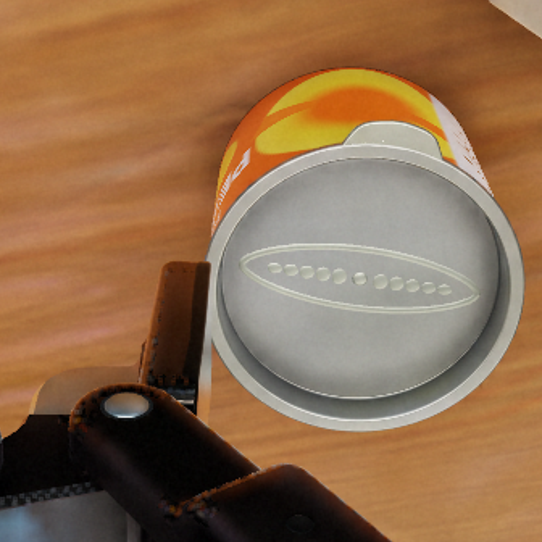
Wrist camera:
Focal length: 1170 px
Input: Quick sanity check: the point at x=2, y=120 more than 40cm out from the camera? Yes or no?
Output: No
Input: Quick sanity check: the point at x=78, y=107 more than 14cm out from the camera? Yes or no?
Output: Yes
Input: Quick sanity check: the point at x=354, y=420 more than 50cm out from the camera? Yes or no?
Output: No
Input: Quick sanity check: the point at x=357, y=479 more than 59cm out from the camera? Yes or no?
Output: No
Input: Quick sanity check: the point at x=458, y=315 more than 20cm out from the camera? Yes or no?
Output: Yes
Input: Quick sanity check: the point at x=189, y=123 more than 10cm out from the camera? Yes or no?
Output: Yes
